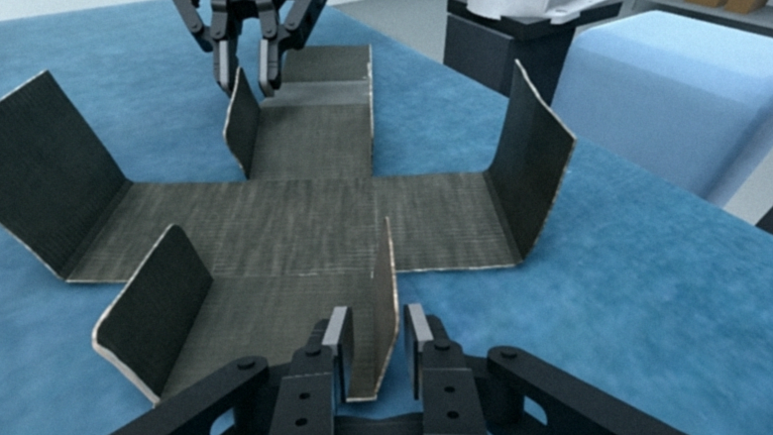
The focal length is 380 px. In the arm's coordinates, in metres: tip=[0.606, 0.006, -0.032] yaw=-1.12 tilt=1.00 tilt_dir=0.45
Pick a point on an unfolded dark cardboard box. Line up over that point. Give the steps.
Unfolded dark cardboard box: at (194, 301)
Where the gripper would land: (379, 355)
Gap right in the picture: about -0.099 m
Gap up in the picture: about 0.045 m
Picture right, in the arm's axes = (cos(yaw), sin(yaw)) = (cos(-1.12), sin(-1.12)) = (0.436, -0.900)
Picture up, in the arm's axes = (-sin(yaw), cos(yaw)) = (0.900, 0.436)
Move = gap right * picture right + gap up * picture up = -0.099 * (0.436, -0.900) + 0.045 * (0.900, 0.436) = (-0.003, 0.109) m
New position = tip + move = (0.606, 0.006) + (-0.003, 0.109) = (0.603, 0.115) m
Distance to move = sqrt((-0.003)^2 + 0.109^2) = 0.109 m
Lined up already (within 0.02 m)? 0.109 >= 0.02, so no
